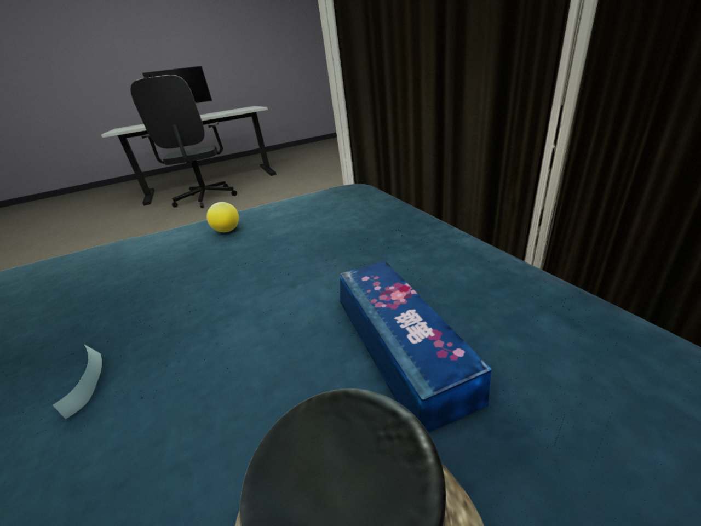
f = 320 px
[request] More than 120 centimeters between the camera and the yellow ball at (222, 216)?
[reply] no
[request] Which is farther out, the surface at (257, 313) or the blue long box at (414, 338)?
[reply] the surface at (257, 313)
[request] Quick one: depth of the surface at (568, 87)? Report lengths in cm.
[reply] 73.7 centimeters
[request] Which one is closer to the lens, the surface at (477, 228) or the curved strip at (85, 388), in this image?
[reply] the curved strip at (85, 388)
